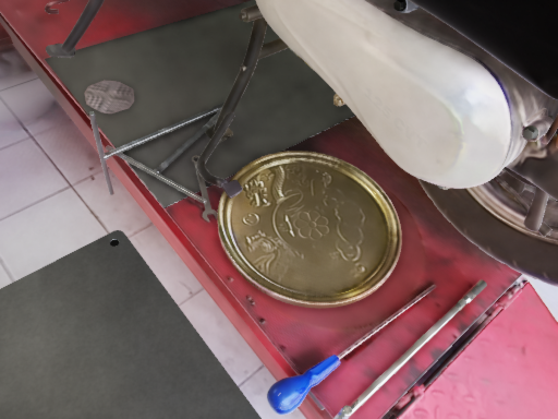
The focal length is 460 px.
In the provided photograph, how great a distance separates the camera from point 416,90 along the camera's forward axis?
1.303ft

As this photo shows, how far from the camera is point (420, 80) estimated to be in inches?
15.46

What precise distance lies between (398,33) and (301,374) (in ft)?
1.22

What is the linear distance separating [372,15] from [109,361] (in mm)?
482

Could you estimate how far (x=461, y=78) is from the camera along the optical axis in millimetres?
381

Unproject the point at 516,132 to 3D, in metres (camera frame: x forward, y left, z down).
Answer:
(0.396, -0.205, -0.066)

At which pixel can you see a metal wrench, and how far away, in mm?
(208,207), 657 mm

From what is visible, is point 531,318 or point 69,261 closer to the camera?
point 69,261

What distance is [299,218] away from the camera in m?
0.67

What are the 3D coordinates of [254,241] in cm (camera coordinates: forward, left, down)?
(63.3, 3.4, 4.4)

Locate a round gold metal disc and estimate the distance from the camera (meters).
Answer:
(319, 235), 0.655 meters

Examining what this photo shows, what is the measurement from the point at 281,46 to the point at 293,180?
0.20m

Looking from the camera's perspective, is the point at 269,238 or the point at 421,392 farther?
the point at 421,392

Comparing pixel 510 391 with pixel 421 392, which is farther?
pixel 510 391

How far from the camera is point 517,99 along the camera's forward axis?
0.39m

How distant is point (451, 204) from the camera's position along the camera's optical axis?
0.61 meters

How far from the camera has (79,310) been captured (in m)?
0.58

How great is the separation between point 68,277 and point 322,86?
55.1 cm

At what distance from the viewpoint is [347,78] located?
1.518 feet

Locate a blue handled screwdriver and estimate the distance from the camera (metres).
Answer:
[287, 402], 0.491 metres
